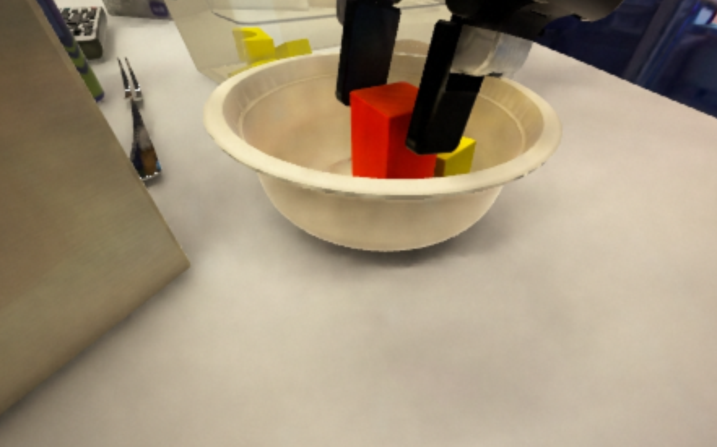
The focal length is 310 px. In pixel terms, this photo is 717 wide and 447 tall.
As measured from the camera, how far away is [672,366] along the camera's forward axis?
0.347ft

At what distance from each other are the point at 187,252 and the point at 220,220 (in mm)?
25

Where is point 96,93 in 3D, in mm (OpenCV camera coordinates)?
(-219, -109, 281)

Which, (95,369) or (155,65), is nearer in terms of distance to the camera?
(95,369)

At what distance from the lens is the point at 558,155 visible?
0.738 feet

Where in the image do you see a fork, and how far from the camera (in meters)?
(150, 168), 0.204 meters

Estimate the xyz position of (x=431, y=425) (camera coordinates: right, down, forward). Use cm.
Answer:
(2.4, 6.6, 9.5)

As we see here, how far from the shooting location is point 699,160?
0.724 ft

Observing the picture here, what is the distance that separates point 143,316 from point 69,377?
2.7cm

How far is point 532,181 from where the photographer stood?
199 millimetres

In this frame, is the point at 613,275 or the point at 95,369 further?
the point at 613,275

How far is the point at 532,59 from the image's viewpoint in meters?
0.43

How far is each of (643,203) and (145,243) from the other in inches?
10.55

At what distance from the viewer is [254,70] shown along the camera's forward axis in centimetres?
16.5

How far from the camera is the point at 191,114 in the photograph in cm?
27.2

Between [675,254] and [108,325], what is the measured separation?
0.26 meters

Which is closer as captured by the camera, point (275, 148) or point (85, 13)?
point (275, 148)

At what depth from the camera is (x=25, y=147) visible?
88 mm
